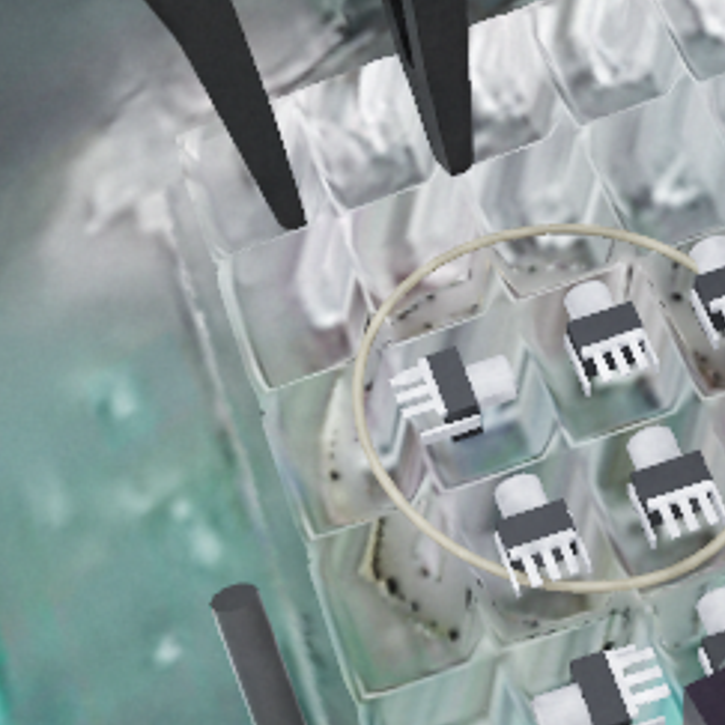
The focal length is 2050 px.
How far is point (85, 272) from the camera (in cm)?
31.9
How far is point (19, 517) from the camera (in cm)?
30.1
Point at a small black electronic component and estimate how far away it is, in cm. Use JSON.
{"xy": [463, 392], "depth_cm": 28.3}
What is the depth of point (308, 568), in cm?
28.9
